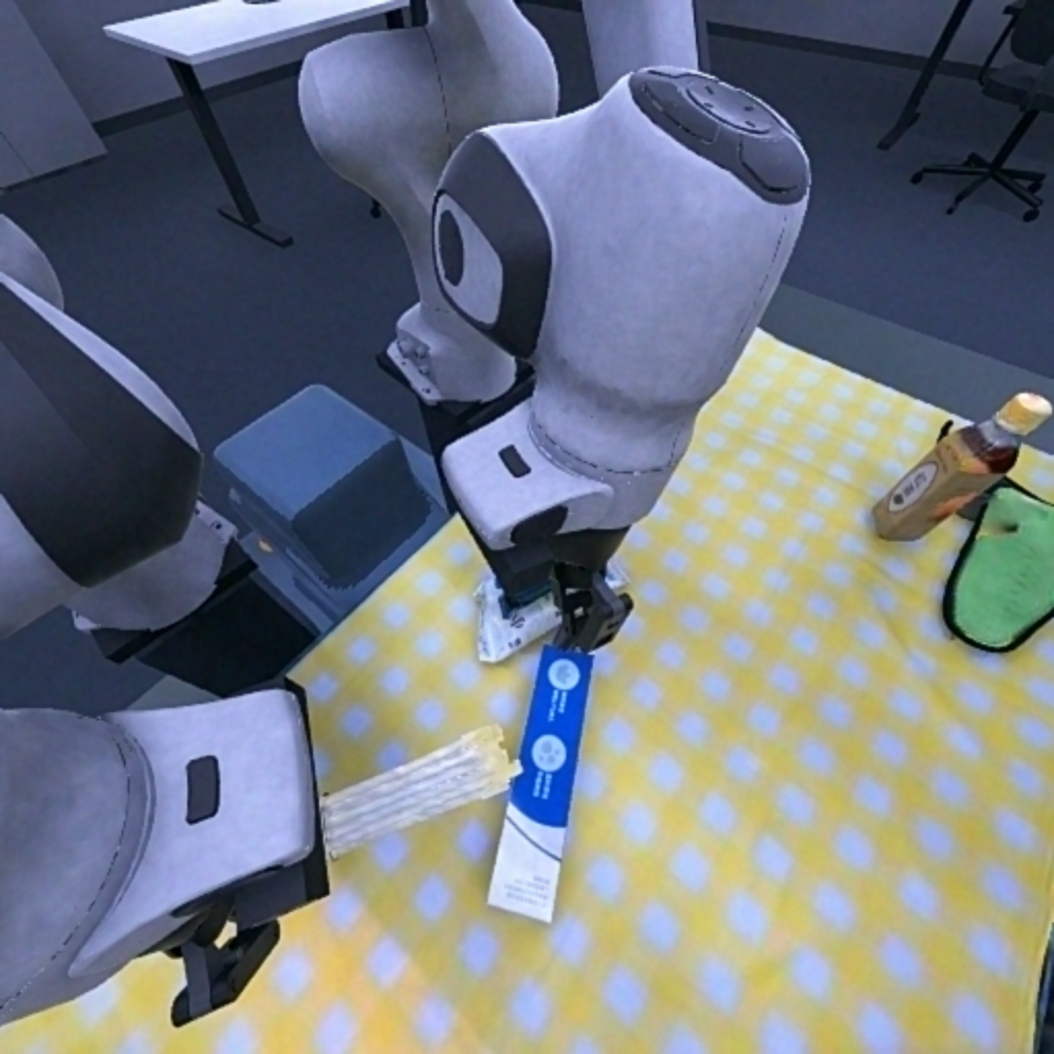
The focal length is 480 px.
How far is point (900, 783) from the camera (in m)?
0.452
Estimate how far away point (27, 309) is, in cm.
14.5
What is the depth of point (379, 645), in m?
0.535
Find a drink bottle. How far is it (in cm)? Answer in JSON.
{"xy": [902, 511], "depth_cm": 55.5}
